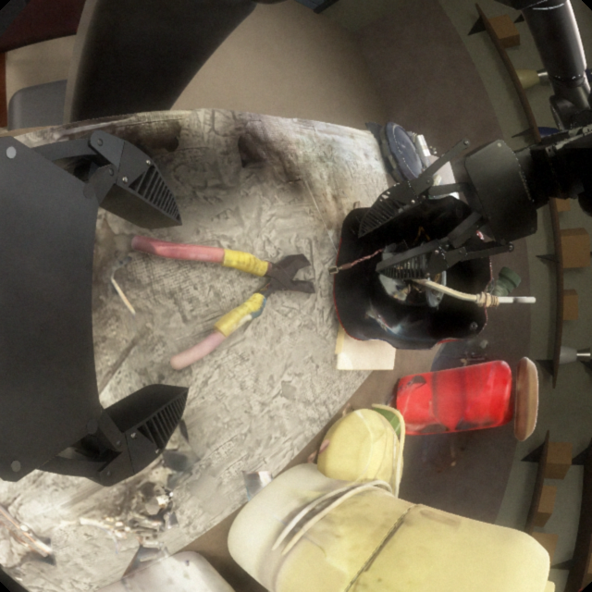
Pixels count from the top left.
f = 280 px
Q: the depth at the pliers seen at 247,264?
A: 27.1 centimeters.
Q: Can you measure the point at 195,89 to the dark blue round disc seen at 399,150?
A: 102.6 centimeters.
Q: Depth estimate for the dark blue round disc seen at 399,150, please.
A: 49.8 centimeters.
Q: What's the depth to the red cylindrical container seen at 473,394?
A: 39.2 centimeters.
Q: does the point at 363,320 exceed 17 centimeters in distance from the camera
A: Yes.
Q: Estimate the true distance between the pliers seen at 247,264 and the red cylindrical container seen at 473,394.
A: 41.5 centimeters.
